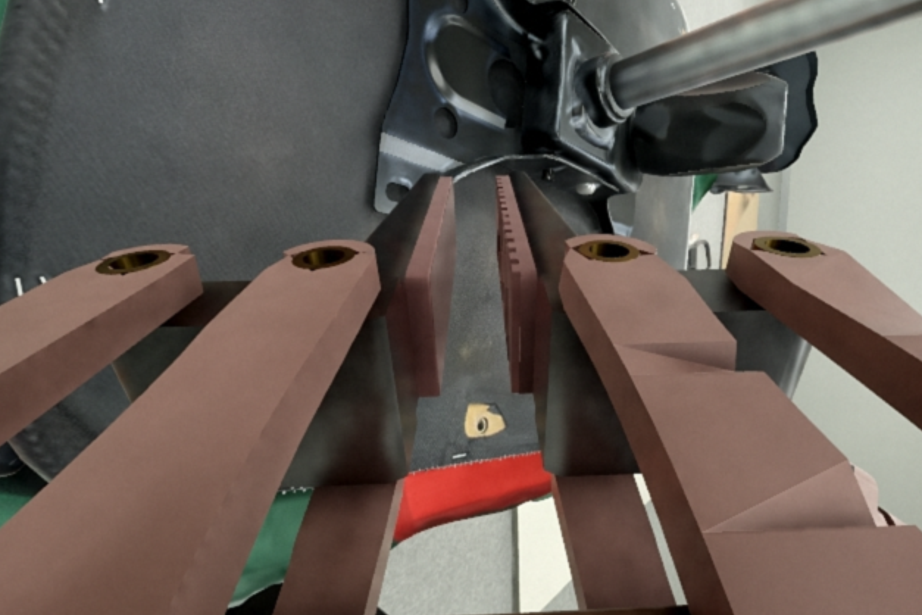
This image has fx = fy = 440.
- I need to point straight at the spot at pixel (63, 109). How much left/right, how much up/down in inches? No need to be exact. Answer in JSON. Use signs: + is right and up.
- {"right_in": -5, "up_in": 1}
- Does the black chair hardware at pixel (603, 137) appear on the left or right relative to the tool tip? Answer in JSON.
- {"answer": "right"}
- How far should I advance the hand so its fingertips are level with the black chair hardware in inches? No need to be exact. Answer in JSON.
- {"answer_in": 7}
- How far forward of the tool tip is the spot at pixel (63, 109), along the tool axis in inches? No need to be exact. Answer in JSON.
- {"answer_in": 2}
